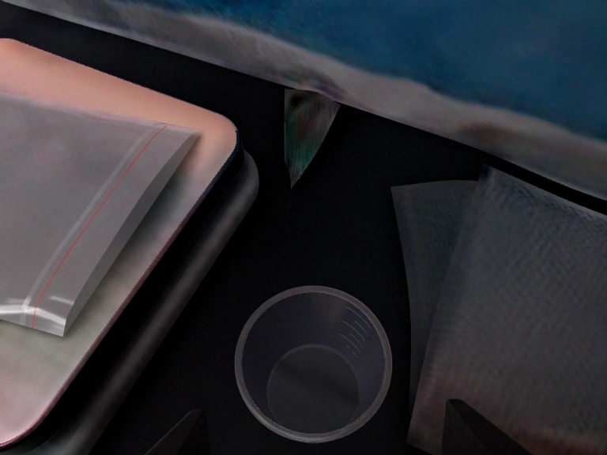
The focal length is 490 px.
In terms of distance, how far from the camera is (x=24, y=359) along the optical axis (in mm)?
131

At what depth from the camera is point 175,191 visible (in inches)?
6.25

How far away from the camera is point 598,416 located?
13.7 cm

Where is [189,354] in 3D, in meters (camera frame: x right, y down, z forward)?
(-0.038, 0.042, 0.163)

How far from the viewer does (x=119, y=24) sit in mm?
242

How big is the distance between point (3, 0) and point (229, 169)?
0.200m

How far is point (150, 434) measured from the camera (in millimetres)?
150

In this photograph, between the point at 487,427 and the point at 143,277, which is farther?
the point at 143,277

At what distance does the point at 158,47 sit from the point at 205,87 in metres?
0.040

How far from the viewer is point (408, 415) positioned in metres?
0.151

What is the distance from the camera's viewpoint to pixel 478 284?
0.530 feet

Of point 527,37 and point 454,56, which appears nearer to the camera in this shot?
point 527,37

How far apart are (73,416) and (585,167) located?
191mm

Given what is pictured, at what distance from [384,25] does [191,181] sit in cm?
8.2

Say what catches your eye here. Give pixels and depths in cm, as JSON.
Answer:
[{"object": "small clear measuring cup", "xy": [286, 356], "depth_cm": 15.9}, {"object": "dark triangular scrap", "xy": [309, 122], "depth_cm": 20.3}]

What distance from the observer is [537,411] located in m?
0.138

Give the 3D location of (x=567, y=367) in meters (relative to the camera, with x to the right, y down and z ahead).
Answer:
(0.077, 0.041, 0.143)

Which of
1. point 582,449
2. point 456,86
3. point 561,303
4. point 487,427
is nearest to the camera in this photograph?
point 487,427
